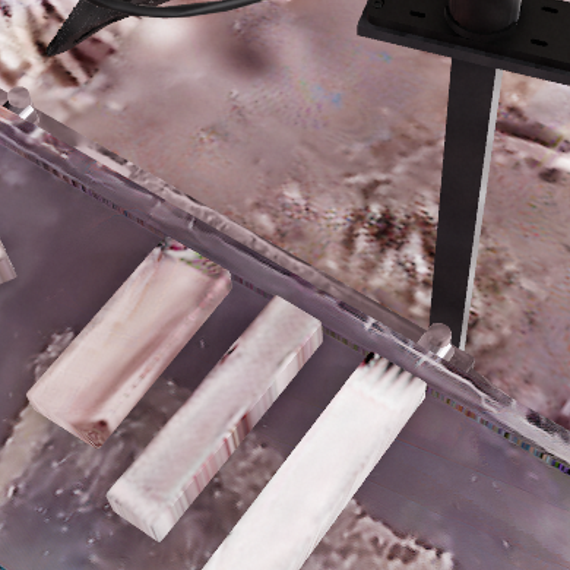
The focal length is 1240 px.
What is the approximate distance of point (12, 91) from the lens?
3.807ft

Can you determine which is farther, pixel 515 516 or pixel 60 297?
pixel 60 297

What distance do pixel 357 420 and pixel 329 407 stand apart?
0.075ft

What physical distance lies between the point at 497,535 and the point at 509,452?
6.6cm

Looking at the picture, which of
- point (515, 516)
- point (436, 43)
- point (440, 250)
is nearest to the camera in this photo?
point (515, 516)

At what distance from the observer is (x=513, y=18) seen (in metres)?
1.078

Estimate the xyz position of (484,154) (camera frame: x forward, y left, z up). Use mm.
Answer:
(1227, -198, 130)

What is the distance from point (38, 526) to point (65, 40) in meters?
0.355

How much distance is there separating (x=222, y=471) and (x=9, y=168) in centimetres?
33.7

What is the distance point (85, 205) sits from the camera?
103.7 centimetres

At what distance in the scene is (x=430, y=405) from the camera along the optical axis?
0.919m

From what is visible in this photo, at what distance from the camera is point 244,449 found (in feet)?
2.985

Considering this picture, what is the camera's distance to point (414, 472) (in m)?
0.891

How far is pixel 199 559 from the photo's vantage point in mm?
866

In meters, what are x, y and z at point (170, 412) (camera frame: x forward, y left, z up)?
(0.930, 0.086, -0.096)

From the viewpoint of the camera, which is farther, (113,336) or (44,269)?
(44,269)

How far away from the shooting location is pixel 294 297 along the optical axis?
0.971 metres
